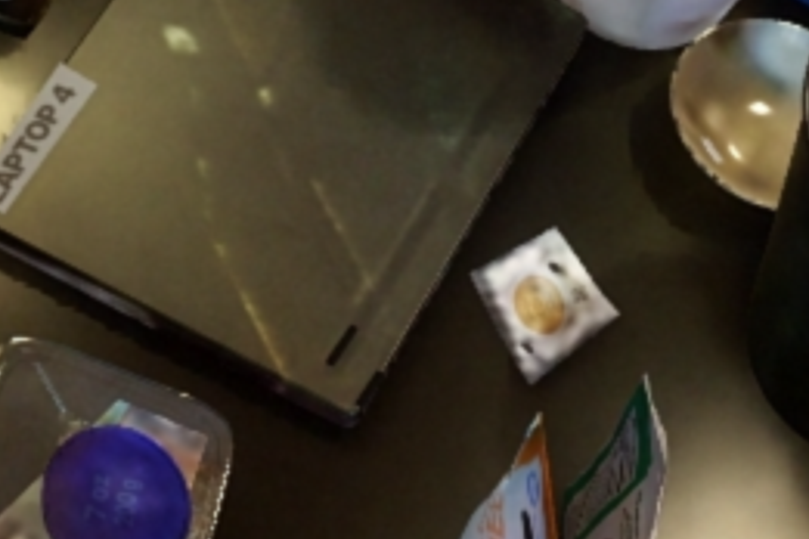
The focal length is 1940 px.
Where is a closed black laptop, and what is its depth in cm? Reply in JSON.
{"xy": [246, 187], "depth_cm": 129.7}
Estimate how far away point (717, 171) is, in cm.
141.5
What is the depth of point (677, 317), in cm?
137.0
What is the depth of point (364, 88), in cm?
136.0
